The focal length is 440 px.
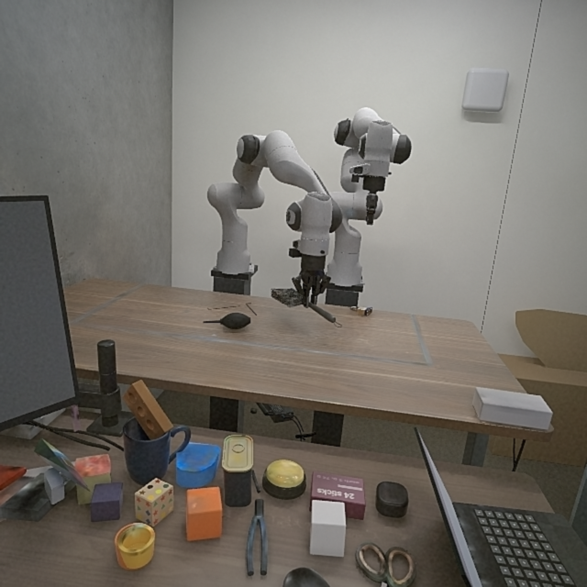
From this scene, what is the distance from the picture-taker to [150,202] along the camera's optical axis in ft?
7.289

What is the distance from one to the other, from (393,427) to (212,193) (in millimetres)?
1610

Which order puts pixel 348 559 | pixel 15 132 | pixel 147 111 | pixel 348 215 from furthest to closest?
1. pixel 147 111
2. pixel 348 215
3. pixel 15 132
4. pixel 348 559

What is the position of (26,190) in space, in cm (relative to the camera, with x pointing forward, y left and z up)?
(137.4, 83.6, 32.3)

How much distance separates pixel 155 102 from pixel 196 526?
79.71 inches

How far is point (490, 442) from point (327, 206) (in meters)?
1.763

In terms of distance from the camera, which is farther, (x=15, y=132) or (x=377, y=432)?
(x=377, y=432)

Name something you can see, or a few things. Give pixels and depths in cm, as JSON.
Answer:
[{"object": "white box", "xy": [538, 418], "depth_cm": 91.0}, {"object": "small black case", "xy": [393, 499], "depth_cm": 78.0}, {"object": "small pliers", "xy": [259, 515], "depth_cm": 74.8}]

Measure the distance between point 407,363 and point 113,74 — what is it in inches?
62.93

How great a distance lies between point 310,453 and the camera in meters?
0.937

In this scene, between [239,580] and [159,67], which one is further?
[159,67]

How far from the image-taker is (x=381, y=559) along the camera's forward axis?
0.680m

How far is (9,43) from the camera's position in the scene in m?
1.249

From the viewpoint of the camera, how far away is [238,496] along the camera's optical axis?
766 mm

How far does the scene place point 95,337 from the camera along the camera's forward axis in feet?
3.949

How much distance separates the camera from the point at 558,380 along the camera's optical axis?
2.178 m

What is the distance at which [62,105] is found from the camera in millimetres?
1496

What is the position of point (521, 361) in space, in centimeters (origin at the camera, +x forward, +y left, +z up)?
(237.0, -122.9, -36.9)
